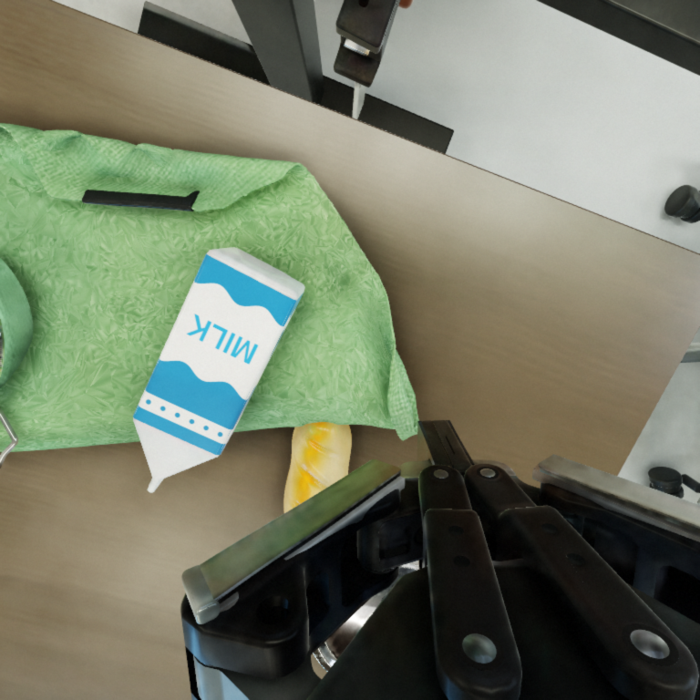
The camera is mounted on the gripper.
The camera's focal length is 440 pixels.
### depth from camera for the point at [493, 280]
(1) 31.6 cm
(2) 21.3 cm
(2) 21.3 cm

### how far away is the point at [509, 22] from the camera in this shot
(1) 81.8 cm
(2) 166.0 cm
(3) 336.8 cm
(4) 683.3 cm
(1) 81.8 cm

### The point at [467, 422]: less than 50 cm from camera?
(1) Yes
(2) No
(1) Yes

### what depth is the point at [417, 80] at
(1) 39.2 cm
(2) 83.6 cm
(3) 18.4 cm
(4) 8.6 cm
(2) 83.6 cm

### need distance the point at [326, 245] to the point at [416, 363]
(1) 3.0 cm
(2) 4.7 cm
(3) 7.4 cm
(3) 7.4 cm

### For this image, determine the depth of the point at [149, 172].
(1) 69.7 cm
(2) 10.4 cm
(3) 19.6 cm
(4) 36.9 cm
(3) 19.6 cm

### Would the point at [326, 245] be more than 40 cm from the camera in this shot?
(1) No
(2) Yes
(1) No

### Work out how far the point at [416, 363] is from the camera's viewpoint.
(1) 48.6 cm
(2) 22.3 cm
(2) 22.3 cm

